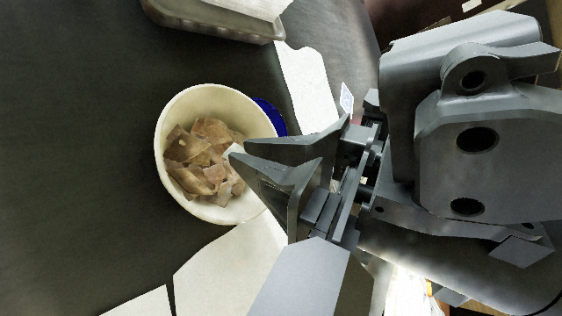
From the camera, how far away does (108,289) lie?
13.9cm

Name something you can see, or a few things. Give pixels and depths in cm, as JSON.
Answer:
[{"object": "napkin tray", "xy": [246, 25], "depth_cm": 26.0}, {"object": "playing card", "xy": [349, 100], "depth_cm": 53.4}]

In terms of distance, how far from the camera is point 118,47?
174mm

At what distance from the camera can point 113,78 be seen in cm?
16.7

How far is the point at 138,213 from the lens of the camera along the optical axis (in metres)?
0.16

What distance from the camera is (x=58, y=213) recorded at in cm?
12.9

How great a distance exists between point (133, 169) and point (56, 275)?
7.7 centimetres

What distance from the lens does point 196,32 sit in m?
0.23

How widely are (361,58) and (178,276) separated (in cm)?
80.6

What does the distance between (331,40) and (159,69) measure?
1.606 feet

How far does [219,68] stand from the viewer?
0.25 m

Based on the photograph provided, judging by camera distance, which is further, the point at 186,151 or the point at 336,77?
the point at 336,77

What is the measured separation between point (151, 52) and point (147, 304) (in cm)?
21.9

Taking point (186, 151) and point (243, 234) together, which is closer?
point (186, 151)

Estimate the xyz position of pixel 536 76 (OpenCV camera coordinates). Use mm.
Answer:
(55, -17, 42)

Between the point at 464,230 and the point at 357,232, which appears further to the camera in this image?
the point at 357,232

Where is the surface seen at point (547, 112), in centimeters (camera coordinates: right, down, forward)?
(4.4, -0.7, 3.2)

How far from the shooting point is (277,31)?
308 mm
